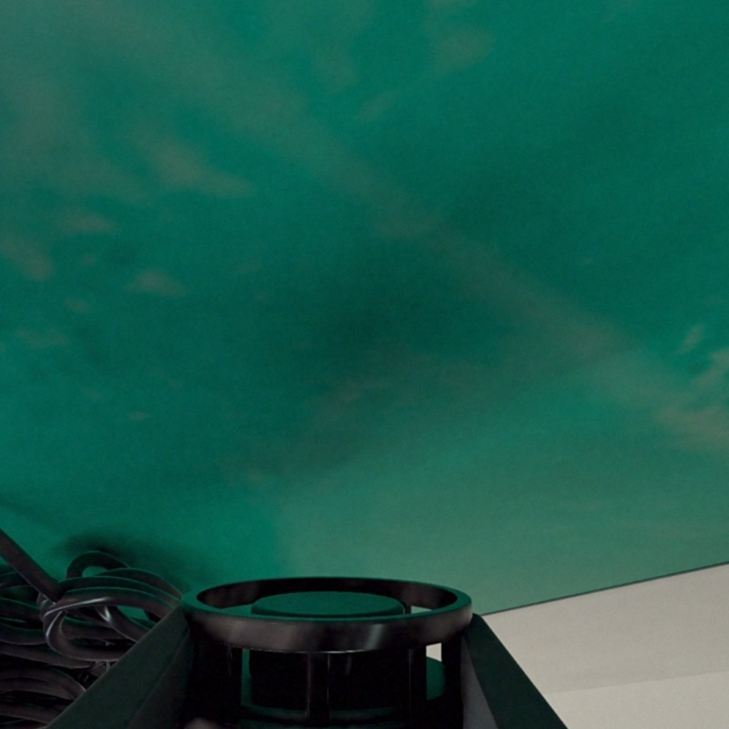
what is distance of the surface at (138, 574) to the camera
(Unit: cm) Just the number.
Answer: 19.4
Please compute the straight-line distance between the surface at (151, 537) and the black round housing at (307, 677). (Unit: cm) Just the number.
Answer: 11.6
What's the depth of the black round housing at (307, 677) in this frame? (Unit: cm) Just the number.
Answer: 8.4
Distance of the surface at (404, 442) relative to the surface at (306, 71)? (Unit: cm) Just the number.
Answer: 8.3
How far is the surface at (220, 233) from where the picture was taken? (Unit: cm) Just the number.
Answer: 9.2
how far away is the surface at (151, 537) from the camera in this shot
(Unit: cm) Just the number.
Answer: 18.9
